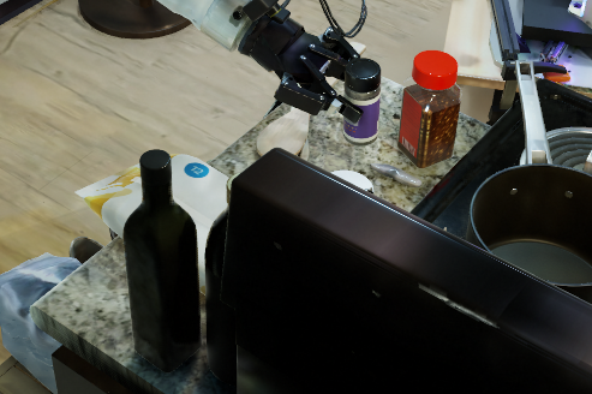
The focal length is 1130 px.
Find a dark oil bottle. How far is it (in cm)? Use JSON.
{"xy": [151, 296], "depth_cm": 112.2}
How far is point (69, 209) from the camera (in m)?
2.58
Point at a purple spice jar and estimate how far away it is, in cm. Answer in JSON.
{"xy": [350, 131], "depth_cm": 142.1}
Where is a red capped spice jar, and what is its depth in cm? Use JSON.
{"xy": [430, 111], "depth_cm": 139.3}
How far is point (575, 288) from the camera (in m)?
1.07
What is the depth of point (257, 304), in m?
0.99
